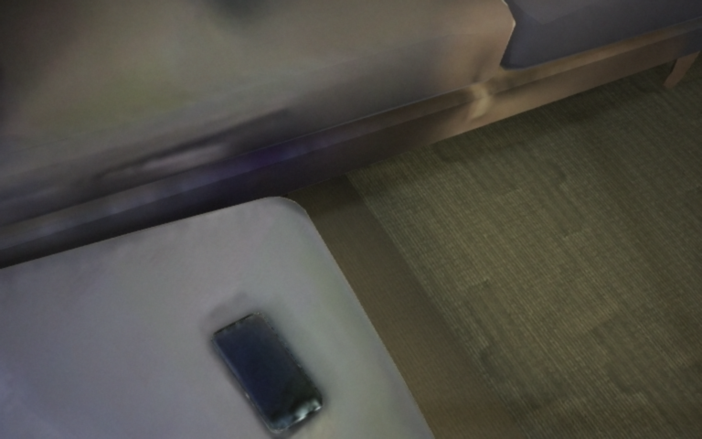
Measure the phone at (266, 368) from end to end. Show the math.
Physical size ≈ 16.0 cm
Edge pixels: (234, 321), (302, 421)
Apparent size = √((302 − 234)² + (421 − 321)²) = 121 px
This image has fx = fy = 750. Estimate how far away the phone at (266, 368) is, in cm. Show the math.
Distance = focal length × physical size / apparent size = 750 × 16.0 / 121 = 99.2 cm
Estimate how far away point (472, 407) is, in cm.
143.4
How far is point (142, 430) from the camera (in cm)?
88.1
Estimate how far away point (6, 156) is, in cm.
108.8
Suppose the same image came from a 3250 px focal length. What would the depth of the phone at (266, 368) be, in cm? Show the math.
Distance = focal length × physical size / apparent size = 3250 × 16.0 / 121 = 429.8 cm
